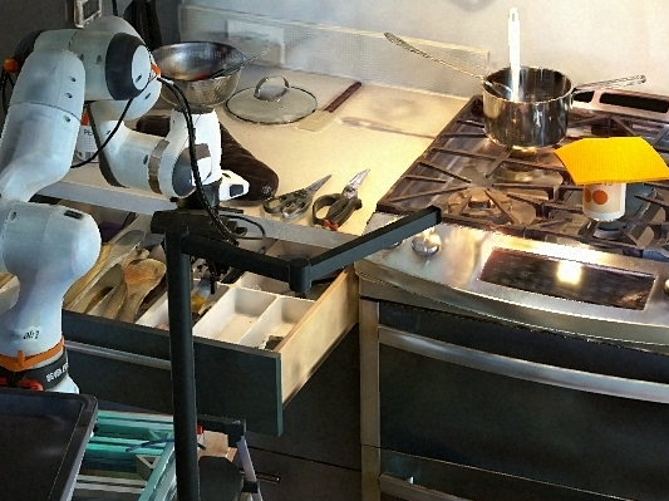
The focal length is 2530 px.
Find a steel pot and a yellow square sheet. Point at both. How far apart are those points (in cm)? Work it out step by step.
Steel pot: at (535, 118), depth ≈ 460.7 cm
Yellow square sheet: at (594, 163), depth ≈ 433.5 cm
Gap in the image plane ≈ 12.6 cm
Depth gap = 460.7 − 433.5 = 27.2 cm
Total distance = √(gap in the image plane² + depth gap²) = √(12.6² + 27.2²) = 30.0 cm
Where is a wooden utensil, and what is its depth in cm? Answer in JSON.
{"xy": [121, 288], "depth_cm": 448.6}
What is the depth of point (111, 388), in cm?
430.0
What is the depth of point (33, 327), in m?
3.780
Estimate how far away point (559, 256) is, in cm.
431.4
